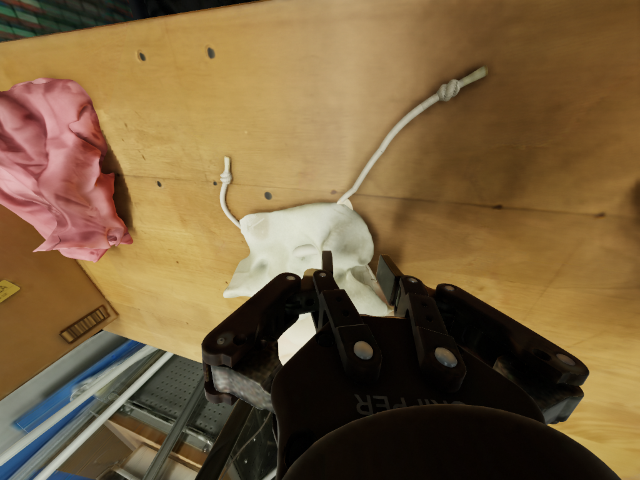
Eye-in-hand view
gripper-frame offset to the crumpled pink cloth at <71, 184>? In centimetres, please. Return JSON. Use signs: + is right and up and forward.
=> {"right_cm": -31.8, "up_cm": 5.8, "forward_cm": 8.4}
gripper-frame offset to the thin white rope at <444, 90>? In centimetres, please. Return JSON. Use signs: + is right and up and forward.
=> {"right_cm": 6.0, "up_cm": 12.6, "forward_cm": 2.1}
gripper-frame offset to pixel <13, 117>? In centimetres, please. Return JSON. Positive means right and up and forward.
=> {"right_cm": -35.4, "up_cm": 12.6, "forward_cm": 8.3}
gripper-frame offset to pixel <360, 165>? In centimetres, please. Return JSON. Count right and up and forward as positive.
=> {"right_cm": 0.8, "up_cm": 7.8, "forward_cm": 5.2}
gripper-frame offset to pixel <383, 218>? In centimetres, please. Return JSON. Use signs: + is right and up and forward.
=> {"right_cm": 3.5, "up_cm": 2.7, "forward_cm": 5.4}
